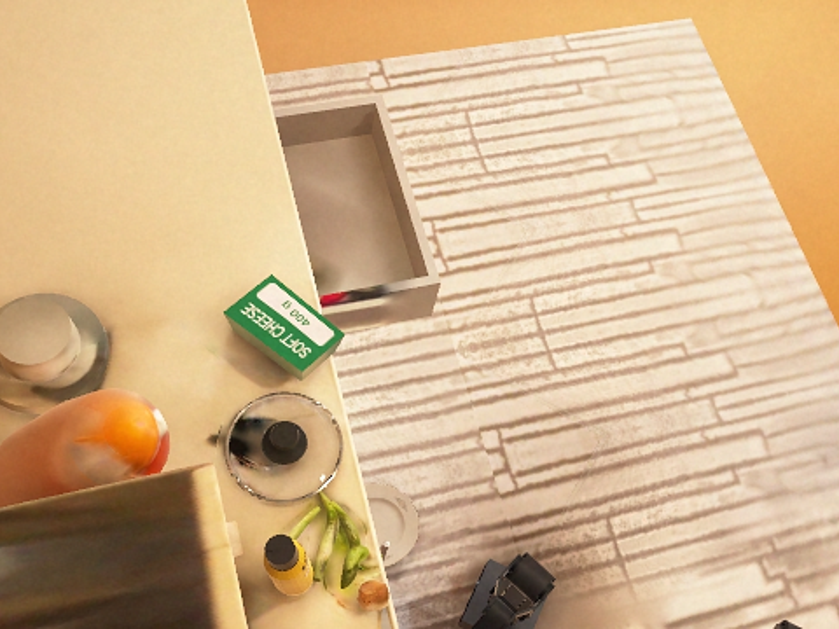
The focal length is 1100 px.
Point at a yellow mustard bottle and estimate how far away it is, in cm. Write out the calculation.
Pixel: (282, 579)
Opposite edges: (271, 579), (309, 562)
Apparent span = √((309 − 271)² + (579 − 562)²) = 42 px
Physical span ≈ 5.2 cm
Distance from the camera = focal length × physical span / apparent span = 1100 × 5.2 / 42 = 136.2 cm
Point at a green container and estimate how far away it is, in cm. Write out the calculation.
Pixel: (294, 334)
Opposite edges: (244, 295), (324, 361)
Apparent span = √((324 − 244)² + (361 − 295)²) = 104 px
Physical span ≈ 14.9 cm
Distance from the camera = focal length × physical span / apparent span = 1100 × 14.9 / 104 = 157.6 cm
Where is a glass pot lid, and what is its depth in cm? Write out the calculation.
Pixel: (299, 448)
Opposite edges: (223, 447), (344, 447)
Apparent span = 344 − 223 = 121 px
Physical span ≈ 16.7 cm
Distance from the camera = focal length × physical span / apparent span = 1100 × 16.7 / 121 = 151.8 cm
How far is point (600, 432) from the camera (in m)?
2.51
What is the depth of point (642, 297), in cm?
269.1
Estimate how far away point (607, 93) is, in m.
2.96
